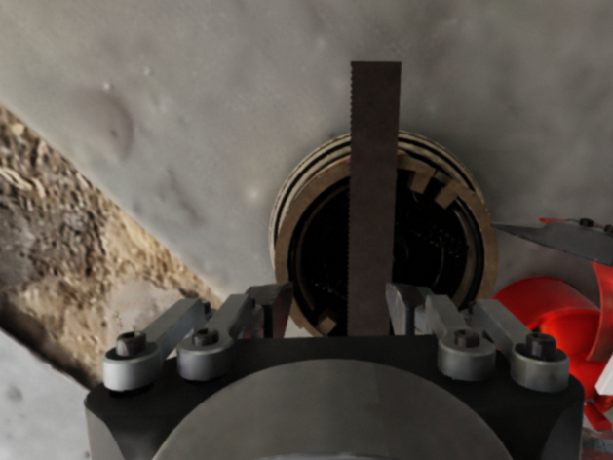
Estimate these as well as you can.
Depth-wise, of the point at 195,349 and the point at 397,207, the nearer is the point at 195,349.
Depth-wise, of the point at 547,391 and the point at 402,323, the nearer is the point at 547,391.
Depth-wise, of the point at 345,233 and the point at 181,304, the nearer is the point at 181,304.
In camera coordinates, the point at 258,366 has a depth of nine centimetres.
